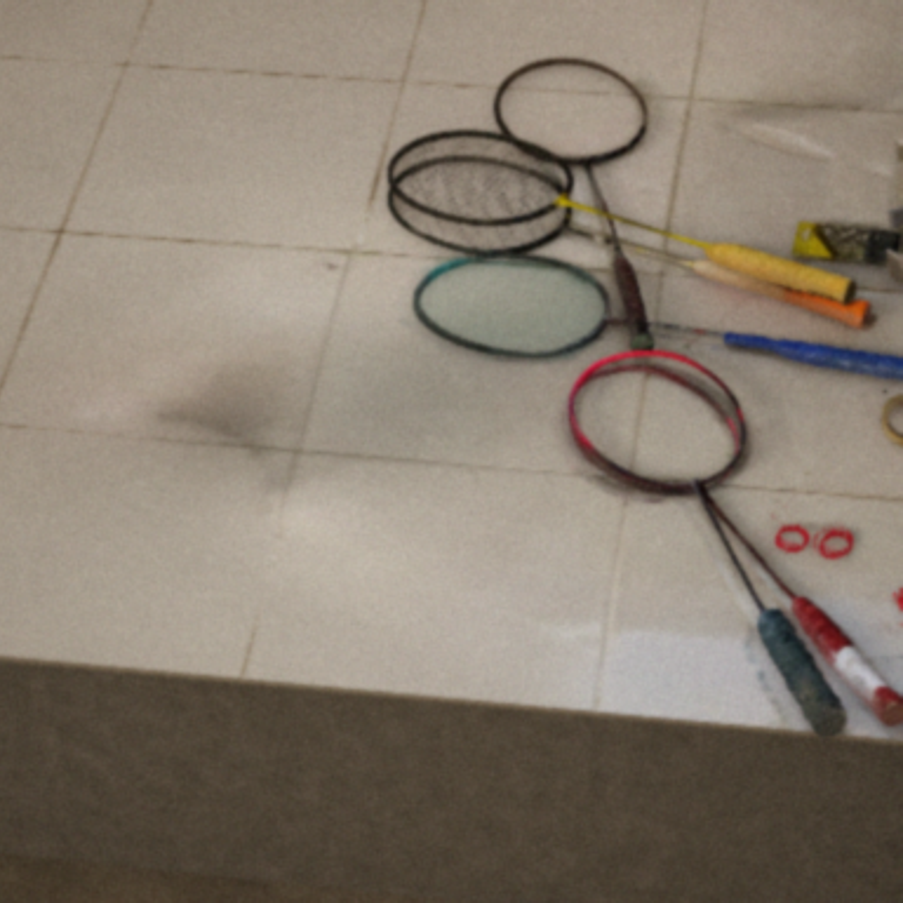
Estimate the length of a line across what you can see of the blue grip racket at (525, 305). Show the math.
Physical size: about 24.8 cm
Endpoints: (413, 305), (610, 305)
Size in the image = 610 - 413 = 197 px
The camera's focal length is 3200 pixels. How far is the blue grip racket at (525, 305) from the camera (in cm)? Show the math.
Depth = focal length * physical size / size in the image = 3200 * 24.8 / 197 = 402.8 cm
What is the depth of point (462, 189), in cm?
423.5
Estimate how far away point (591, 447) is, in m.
3.802
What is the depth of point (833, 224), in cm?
413.1
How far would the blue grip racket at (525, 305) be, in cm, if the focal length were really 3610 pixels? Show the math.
Depth = focal length * physical size / size in the image = 3610 * 24.8 / 197 = 454.5 cm
